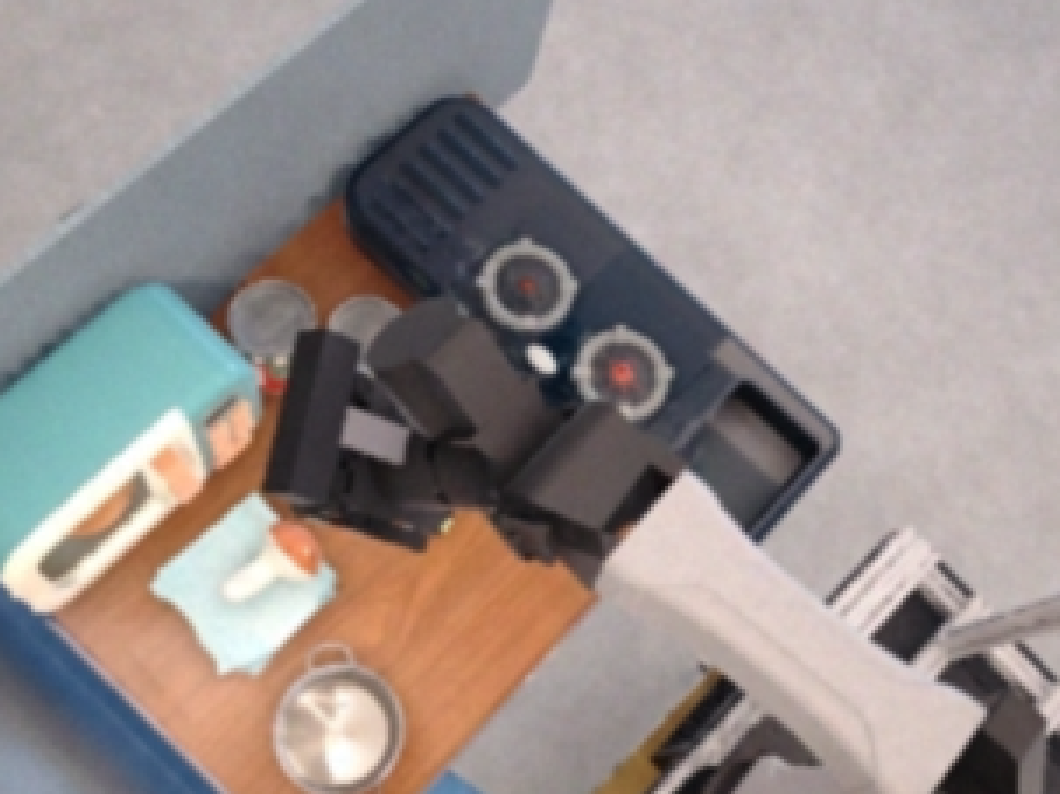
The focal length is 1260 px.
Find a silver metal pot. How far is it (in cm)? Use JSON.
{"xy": [348, 732], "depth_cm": 98.8}
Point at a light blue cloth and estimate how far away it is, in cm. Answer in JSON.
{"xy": [295, 603], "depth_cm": 99.9}
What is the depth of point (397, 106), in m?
1.078
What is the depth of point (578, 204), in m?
1.103
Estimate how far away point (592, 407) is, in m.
0.625
